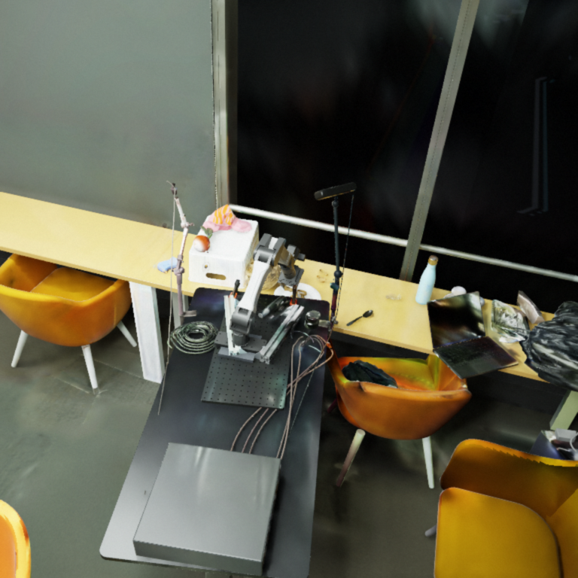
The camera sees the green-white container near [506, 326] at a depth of 266 centimetres.
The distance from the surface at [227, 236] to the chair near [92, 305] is 74 centimetres.
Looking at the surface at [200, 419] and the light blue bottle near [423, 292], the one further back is the light blue bottle near [423, 292].
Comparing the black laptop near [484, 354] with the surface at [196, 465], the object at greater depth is the black laptop near [484, 354].
